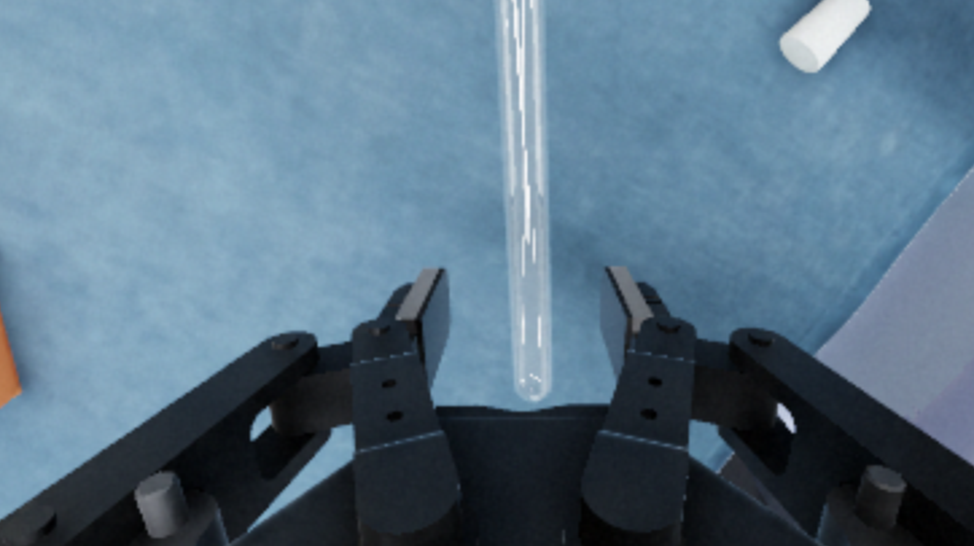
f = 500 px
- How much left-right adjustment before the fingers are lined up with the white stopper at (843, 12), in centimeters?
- About 12.1 cm right, I think.
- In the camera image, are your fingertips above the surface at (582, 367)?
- Yep.
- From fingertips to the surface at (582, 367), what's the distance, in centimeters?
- About 12.2 cm from the surface at (582, 367).
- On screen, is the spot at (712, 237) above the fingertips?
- Yep.
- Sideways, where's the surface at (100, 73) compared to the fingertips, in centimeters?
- 17.8 cm left, roughly.
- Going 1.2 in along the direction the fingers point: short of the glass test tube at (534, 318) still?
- yep
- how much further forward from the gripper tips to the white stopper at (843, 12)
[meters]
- 0.071 m in the pointing direction.
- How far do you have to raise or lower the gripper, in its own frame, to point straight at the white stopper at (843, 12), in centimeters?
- Shift 8.7 cm up.
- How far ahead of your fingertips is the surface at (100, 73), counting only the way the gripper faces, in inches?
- Roughly 3.4 in.
